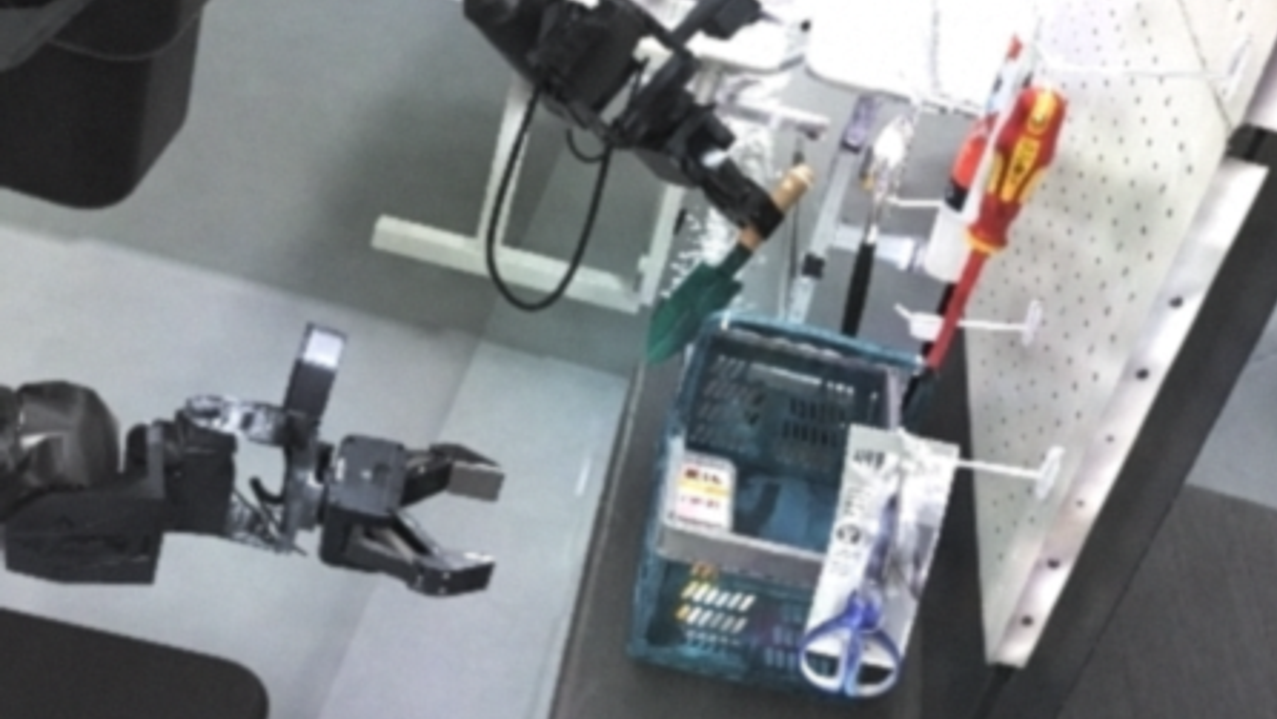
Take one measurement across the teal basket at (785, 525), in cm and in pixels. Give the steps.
Real span ≈ 29.8 cm
Opposite edges: (728, 678), (818, 329)
Span in pixels = √((818 - 728)² + (678 - 329)²) = 360 px
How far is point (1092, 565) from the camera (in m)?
1.071
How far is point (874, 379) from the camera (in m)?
1.598
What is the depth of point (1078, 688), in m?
1.530
